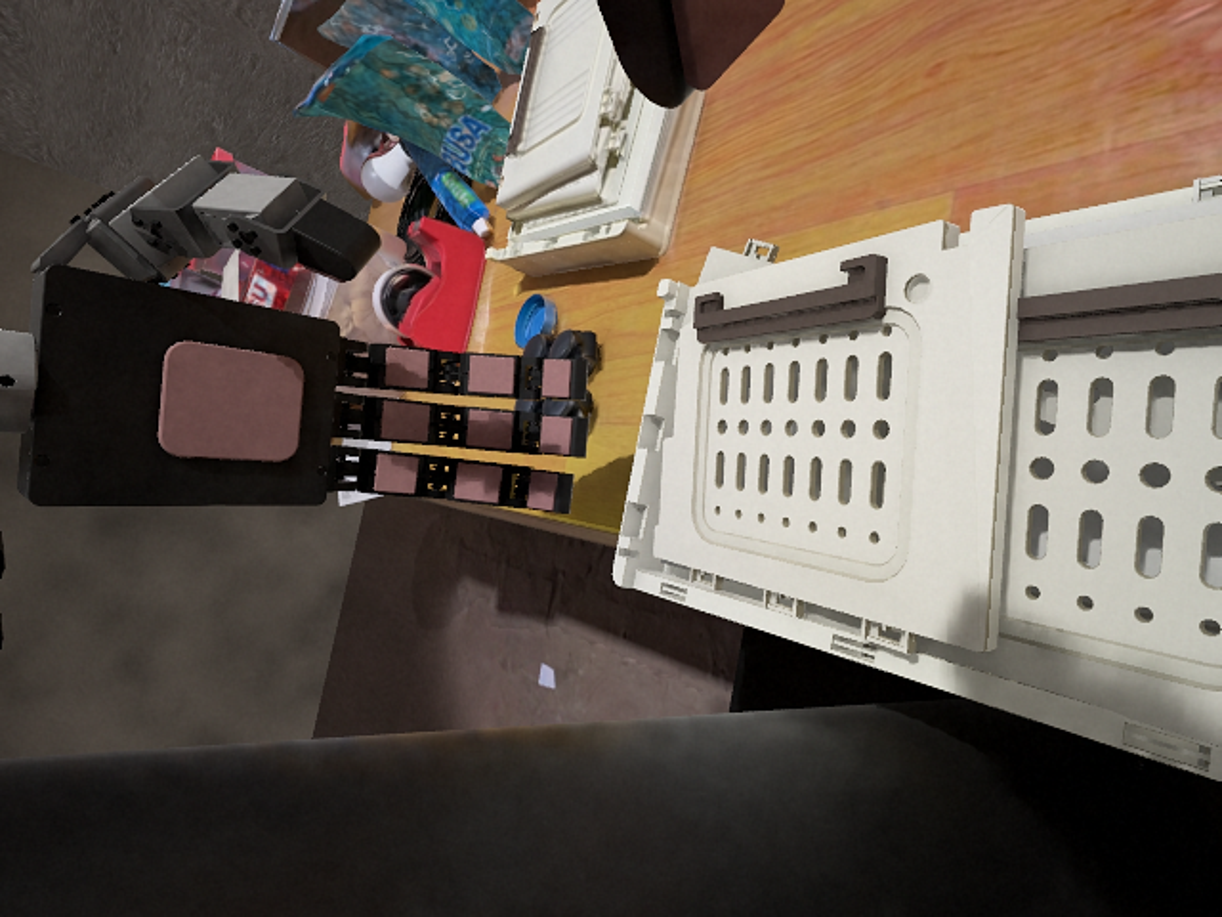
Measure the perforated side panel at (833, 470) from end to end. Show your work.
True size ≈ 17.8 cm
Endpoints: (824, 607), (848, 244)
Apparent size = √((848 - 824)² + (607 - 244)²) = 364 px
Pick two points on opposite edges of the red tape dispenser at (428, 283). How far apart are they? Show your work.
True size ≈ 11.2 cm
Endpoints: (384, 274), (478, 295)
Apparent size = √((478 - 384)² + (295 - 274)²) = 96 px
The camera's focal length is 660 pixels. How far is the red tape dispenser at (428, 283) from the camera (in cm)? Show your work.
Depth = focal length · true size / apparent size = 660 · 11.2 / 96 = 77.0 cm
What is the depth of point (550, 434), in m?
0.42
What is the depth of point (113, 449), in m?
0.30
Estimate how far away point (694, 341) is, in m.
0.41
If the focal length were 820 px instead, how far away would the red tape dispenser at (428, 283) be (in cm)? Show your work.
Depth = focal length · true size / apparent size = 820 · 11.2 / 96 = 95.7 cm
